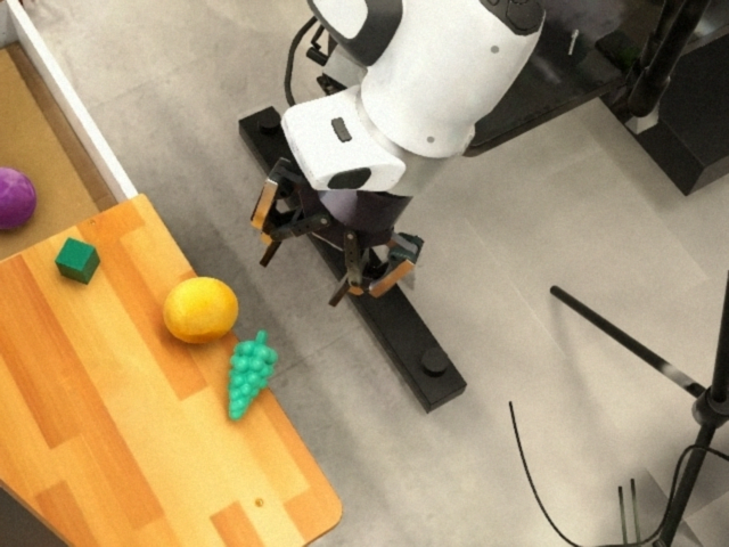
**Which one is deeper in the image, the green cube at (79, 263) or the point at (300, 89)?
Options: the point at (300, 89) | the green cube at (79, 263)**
the point at (300, 89)

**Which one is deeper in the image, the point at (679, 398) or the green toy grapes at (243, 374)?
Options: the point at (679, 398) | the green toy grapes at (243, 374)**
the point at (679, 398)

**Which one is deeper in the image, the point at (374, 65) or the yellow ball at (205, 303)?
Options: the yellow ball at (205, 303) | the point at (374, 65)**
the yellow ball at (205, 303)

